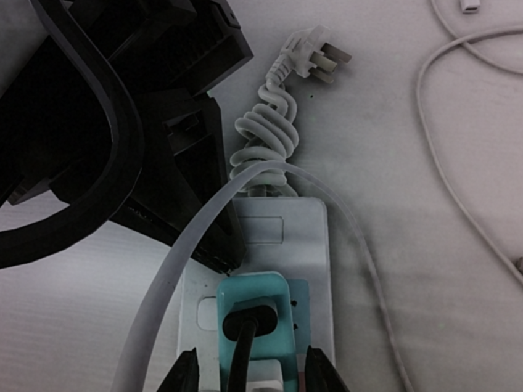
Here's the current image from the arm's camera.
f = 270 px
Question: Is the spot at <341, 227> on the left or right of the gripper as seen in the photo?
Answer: For the spot at <341, 227>, it's right.

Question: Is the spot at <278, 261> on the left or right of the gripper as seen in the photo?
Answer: For the spot at <278, 261>, it's right.

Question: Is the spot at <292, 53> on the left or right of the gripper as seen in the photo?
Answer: For the spot at <292, 53>, it's right.

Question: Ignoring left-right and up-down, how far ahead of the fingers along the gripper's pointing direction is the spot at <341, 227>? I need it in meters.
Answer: 0.084 m more.

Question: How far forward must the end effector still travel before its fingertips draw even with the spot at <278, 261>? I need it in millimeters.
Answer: 51 mm.

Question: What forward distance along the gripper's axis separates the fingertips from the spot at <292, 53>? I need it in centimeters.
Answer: 13.5 cm forward.

